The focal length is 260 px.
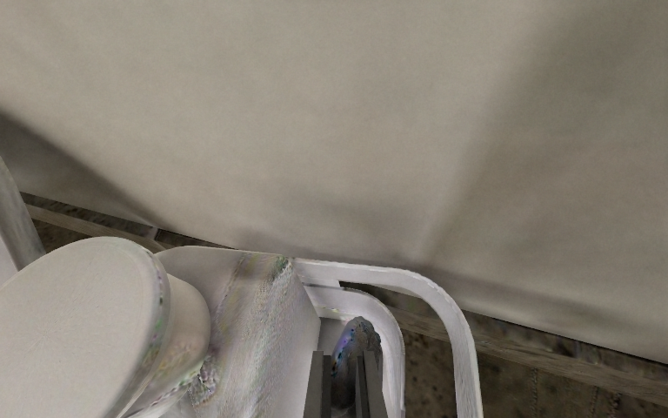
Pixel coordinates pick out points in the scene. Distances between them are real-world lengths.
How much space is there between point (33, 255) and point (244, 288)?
0.11 metres

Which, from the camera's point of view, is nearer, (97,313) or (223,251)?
(97,313)

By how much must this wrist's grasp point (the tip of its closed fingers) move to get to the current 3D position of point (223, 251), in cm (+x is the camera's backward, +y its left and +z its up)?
(-1.5, 5.5, 4.7)

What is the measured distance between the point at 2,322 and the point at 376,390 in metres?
0.11

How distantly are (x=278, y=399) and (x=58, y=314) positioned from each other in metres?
0.10

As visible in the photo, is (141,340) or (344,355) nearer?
(141,340)

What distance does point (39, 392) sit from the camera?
60 millimetres

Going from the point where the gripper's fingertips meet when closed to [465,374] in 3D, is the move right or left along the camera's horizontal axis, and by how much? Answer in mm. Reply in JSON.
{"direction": "right", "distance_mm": 50}

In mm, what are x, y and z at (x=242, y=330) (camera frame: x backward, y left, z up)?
(-97, 34, -45)

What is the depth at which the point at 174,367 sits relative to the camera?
80 mm

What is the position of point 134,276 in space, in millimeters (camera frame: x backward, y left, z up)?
(-73, 56, -19)

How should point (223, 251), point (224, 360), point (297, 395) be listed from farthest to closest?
point (297, 395)
point (223, 251)
point (224, 360)

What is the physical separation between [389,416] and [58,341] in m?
0.16

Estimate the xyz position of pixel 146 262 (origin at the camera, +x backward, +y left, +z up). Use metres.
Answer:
(-0.076, 0.055, -0.016)

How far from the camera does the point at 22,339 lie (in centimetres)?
6.7

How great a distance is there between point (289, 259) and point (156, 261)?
61mm

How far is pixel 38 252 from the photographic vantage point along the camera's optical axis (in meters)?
0.13

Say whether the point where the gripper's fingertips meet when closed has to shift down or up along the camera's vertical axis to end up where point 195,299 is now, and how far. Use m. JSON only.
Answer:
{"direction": "up", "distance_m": 0.033}

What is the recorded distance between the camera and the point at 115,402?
0.195ft

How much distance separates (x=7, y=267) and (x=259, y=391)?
0.461 feet

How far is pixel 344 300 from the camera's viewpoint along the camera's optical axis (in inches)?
7.15

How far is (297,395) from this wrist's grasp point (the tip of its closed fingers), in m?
0.08

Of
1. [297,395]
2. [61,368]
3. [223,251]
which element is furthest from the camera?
[297,395]

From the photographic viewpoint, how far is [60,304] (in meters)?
0.07

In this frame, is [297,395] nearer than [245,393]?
No

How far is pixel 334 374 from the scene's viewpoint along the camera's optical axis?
99 mm

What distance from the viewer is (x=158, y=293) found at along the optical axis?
2.82 inches
